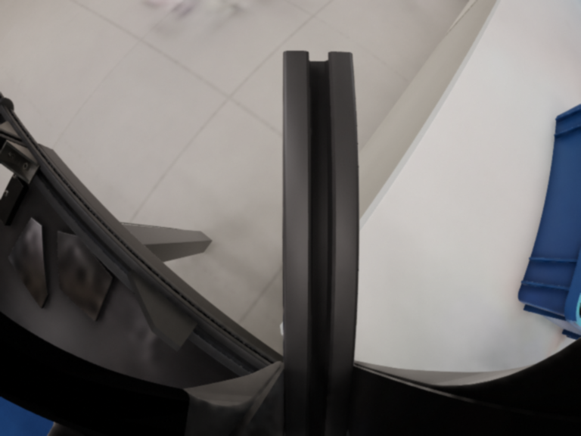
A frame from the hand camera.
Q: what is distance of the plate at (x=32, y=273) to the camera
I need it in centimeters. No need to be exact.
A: 19 cm
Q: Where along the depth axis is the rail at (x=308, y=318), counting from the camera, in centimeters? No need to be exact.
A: 7 cm
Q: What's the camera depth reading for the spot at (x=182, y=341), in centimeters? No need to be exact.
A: 15 cm
